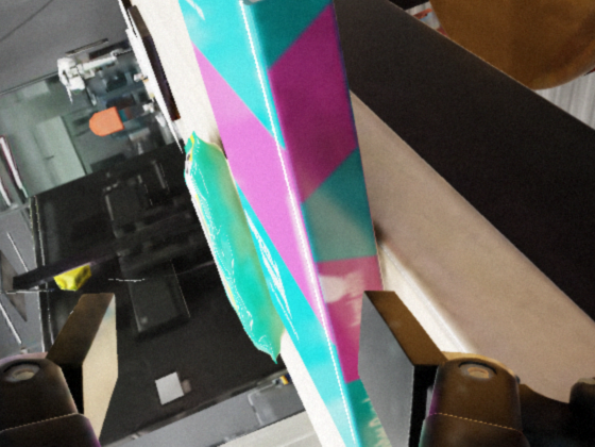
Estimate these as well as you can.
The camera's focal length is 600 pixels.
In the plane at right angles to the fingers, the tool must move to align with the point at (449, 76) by 0.12 m to the right and 0.06 m up.
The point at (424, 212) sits 0.10 m from the gripper's fingertips.
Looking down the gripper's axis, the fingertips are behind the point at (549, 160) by 0.11 m.
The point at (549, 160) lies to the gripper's right.
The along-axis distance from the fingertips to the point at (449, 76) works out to 0.18 m.
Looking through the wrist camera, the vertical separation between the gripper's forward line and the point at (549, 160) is 0.03 m up.
